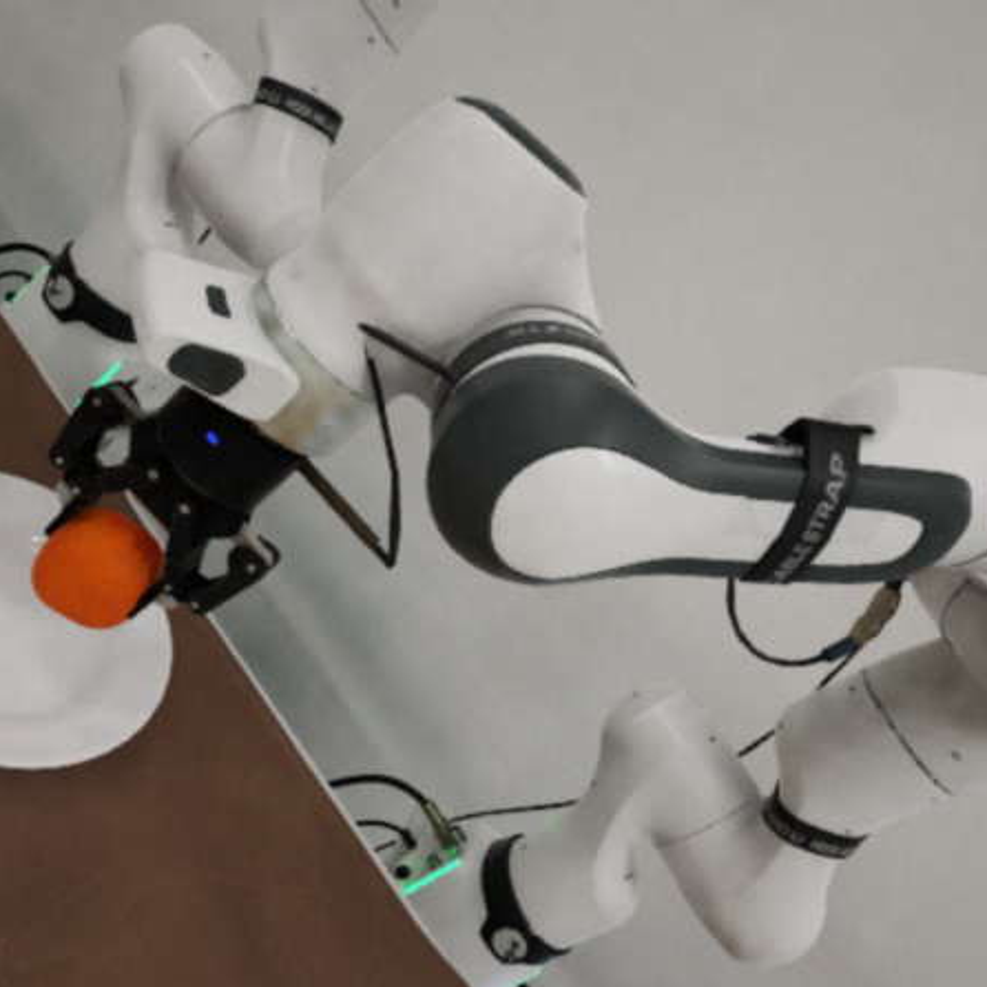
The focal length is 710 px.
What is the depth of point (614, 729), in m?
0.677
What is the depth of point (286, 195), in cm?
68.8
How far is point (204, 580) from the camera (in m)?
0.439
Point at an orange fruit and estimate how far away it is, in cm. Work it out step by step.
Position in the image: (100, 591)
Edges: (59, 614), (132, 521)
Size in pixels = √((132 - 59)² + (614 - 521)²) = 118 px
Real size ≈ 7.0 cm
Distance = focal length × real size / size in pixels = 710 × 7.0 / 118 = 42.1 cm
